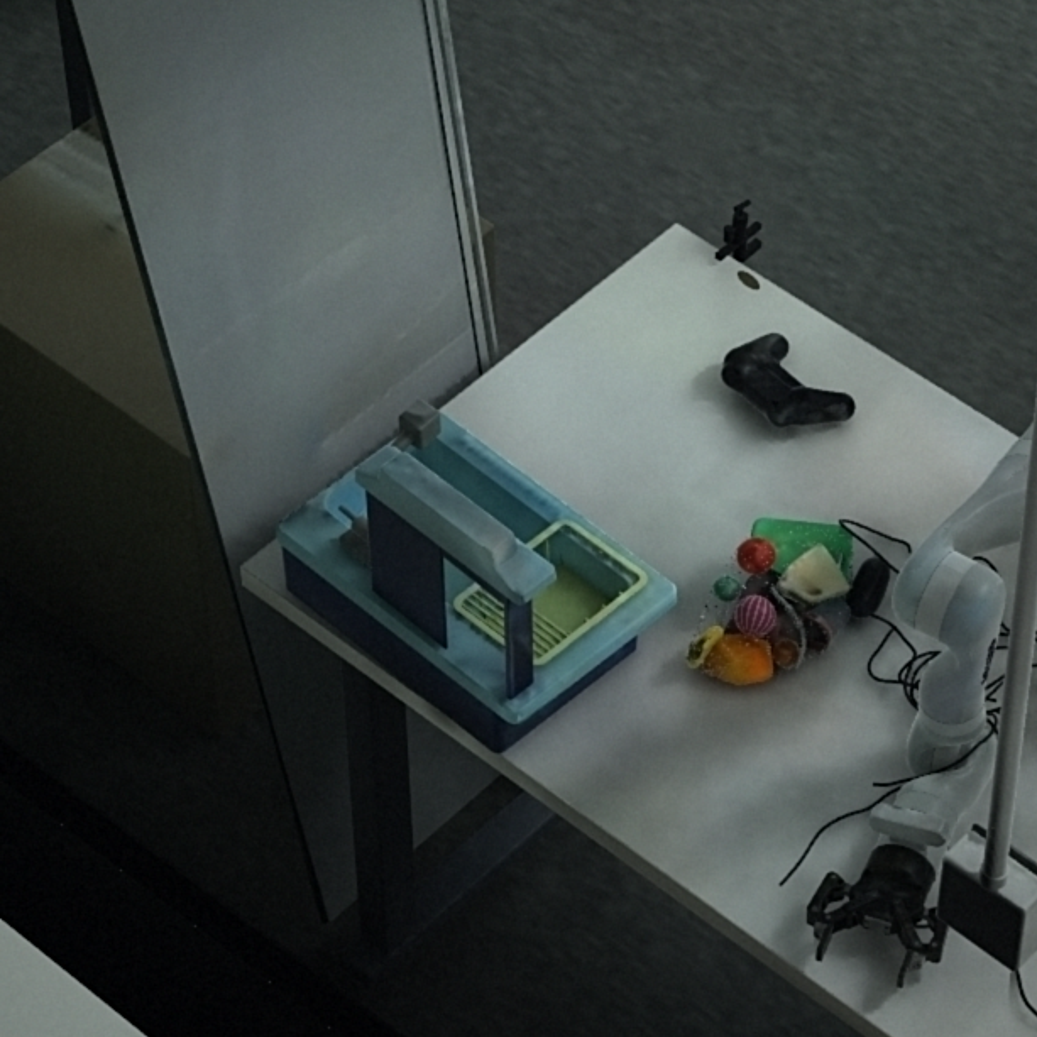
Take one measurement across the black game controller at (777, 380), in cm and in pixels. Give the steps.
True size: about 14.1 cm
Endpoints: (739, 346), (823, 422)
Size in pixels = sqrt((823 - 739)^2 + (422 - 346)^2) = 113 px
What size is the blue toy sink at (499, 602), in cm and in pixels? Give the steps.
True size: about 38.1 cm
Endpoints: (341, 477), (597, 679)
Size in pixels = sqrt((597 - 341)^2 + (679 - 477)^2) = 326 px
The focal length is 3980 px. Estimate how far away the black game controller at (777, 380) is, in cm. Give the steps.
Distance from the camera = focal length * true size / size in pixels = 3980 * 14.1 / 113 = 496.6 cm
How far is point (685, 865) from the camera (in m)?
4.32
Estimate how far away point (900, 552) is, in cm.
461.9
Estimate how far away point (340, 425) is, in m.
4.76
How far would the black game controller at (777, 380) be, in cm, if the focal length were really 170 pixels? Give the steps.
Distance from the camera = focal length * true size / size in pixels = 170 * 14.1 / 113 = 21.2 cm
